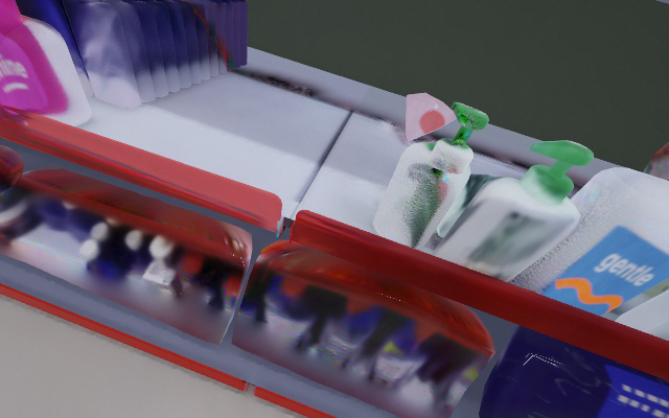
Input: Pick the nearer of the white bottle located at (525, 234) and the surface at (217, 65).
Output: white bottle located at (525, 234)
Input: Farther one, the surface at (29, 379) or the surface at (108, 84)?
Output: surface at (29, 379)
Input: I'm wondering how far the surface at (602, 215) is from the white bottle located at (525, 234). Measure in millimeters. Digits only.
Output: 57
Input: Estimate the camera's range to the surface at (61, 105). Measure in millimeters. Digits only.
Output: 314
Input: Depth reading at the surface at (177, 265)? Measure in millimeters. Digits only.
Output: 451
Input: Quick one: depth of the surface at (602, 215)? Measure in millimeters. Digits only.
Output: 214
